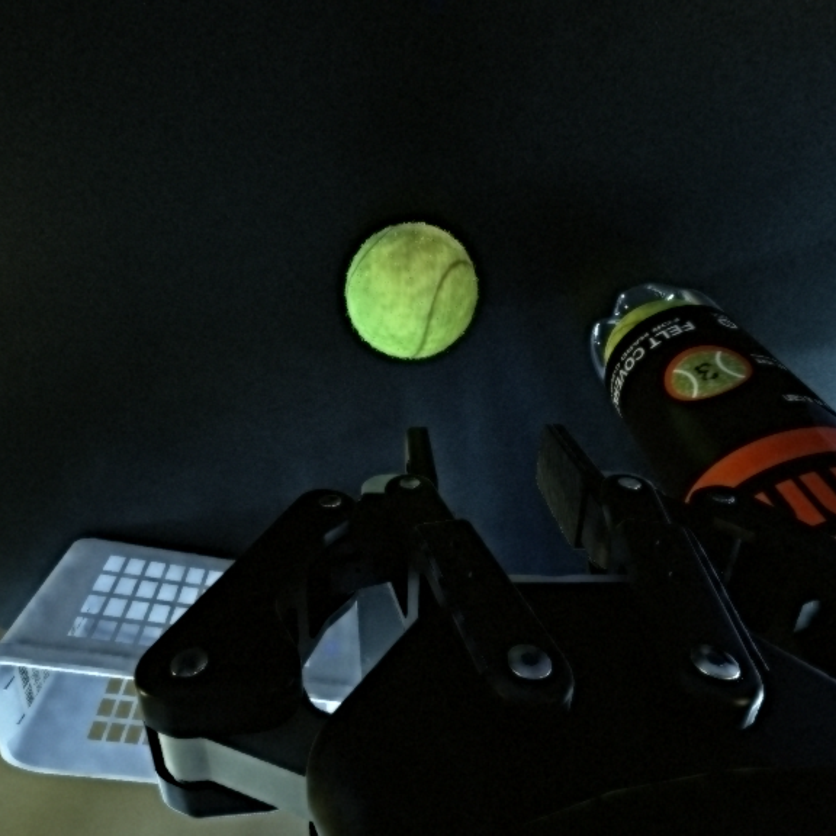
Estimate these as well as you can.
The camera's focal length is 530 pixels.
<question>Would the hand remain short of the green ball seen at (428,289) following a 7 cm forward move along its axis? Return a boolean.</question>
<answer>true</answer>
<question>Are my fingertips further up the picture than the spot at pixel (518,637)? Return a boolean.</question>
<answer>true</answer>
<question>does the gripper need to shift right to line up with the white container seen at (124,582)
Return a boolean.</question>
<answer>false</answer>
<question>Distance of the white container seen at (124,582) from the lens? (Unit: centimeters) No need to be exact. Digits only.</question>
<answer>49</answer>
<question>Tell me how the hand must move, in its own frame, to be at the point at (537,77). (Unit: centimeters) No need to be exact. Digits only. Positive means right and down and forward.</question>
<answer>(4, -13, 14)</answer>
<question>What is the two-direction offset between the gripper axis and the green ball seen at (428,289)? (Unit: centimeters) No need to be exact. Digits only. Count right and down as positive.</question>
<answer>(-1, -4)</answer>
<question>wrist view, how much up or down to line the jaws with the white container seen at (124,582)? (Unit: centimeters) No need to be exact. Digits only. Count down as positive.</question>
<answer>25</answer>
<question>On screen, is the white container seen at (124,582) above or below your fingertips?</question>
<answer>below</answer>
